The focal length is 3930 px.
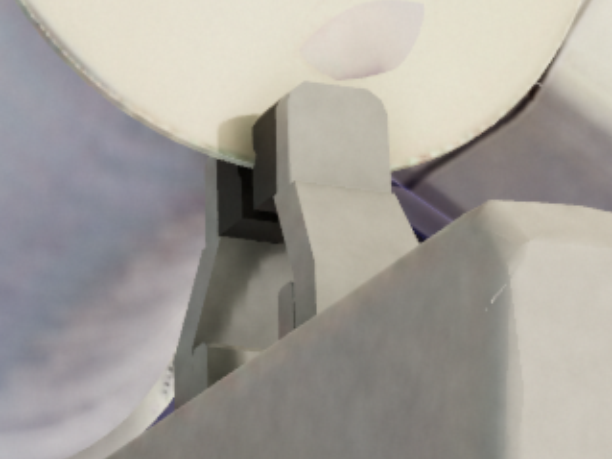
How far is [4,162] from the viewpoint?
2.280 ft

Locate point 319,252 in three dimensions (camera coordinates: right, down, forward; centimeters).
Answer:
(0.2, 0.4, 60.8)

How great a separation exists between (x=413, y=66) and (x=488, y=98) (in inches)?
0.56

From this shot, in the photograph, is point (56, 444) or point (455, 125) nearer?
point (455, 125)

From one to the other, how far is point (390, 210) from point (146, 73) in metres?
0.046

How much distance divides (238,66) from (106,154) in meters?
0.046

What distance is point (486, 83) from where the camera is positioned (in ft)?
2.168

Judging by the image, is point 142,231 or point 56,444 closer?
point 142,231

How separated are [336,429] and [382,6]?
108 millimetres

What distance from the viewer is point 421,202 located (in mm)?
856

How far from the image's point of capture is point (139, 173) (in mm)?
682

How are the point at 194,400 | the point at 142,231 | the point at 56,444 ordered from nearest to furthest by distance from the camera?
the point at 194,400, the point at 142,231, the point at 56,444

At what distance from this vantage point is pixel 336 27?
653 mm

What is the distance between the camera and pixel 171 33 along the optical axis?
0.638 m

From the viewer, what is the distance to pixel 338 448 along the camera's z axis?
572 millimetres

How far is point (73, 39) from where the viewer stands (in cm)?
62.9

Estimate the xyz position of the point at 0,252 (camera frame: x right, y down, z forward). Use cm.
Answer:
(-5.6, 0.4, 71.7)

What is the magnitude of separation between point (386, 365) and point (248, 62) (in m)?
0.097

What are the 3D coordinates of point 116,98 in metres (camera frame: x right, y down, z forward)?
(-0.030, -0.021, 0.629)

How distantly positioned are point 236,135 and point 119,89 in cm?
2.1

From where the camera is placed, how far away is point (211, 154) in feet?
2.080

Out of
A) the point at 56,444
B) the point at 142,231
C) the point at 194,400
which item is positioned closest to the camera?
the point at 194,400
